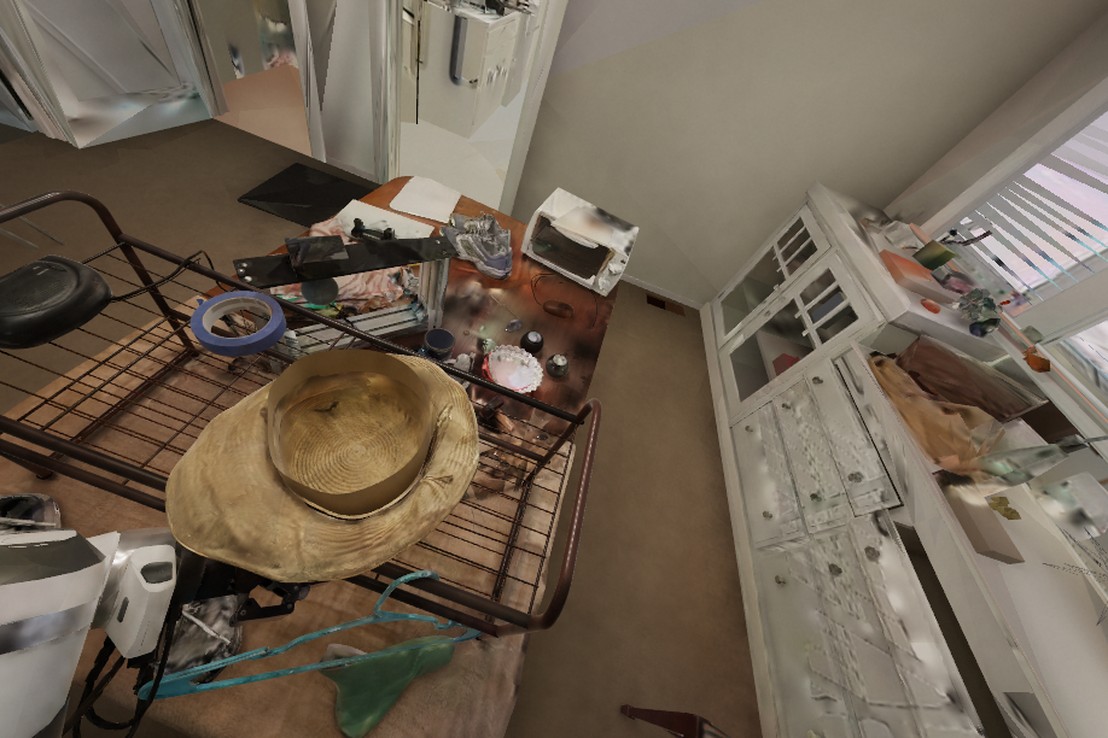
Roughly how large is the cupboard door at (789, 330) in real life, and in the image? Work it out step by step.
Real span ~ 83.8 cm
Edge pixels: (723, 376), (855, 285)
Span in the image = sqrt((855 - 723)**2 + (376 - 285)**2) = 160 px
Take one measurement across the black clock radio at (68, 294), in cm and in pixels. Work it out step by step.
Real span ~ 10.5 cm
Edge pixels: (48, 255), (83, 324)
Span in the image = sqrt((83 - 48)**2 + (324 - 255)**2) = 77 px
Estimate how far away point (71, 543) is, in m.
0.303
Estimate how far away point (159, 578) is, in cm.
35.5
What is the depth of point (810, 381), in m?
1.641
